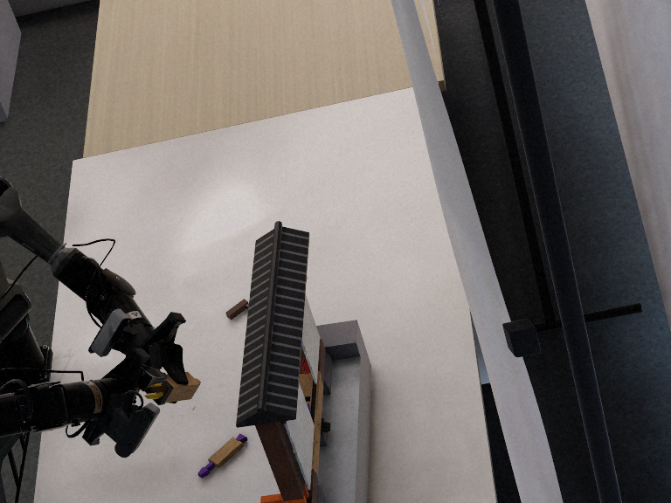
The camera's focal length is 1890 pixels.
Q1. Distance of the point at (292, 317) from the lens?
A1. Depth: 2.72m.

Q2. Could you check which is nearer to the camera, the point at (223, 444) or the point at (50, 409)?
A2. That would be the point at (50, 409).

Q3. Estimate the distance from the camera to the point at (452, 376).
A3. Looks like 3.05m.

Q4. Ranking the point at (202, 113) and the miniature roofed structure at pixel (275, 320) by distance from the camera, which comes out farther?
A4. The point at (202, 113), I'd say.

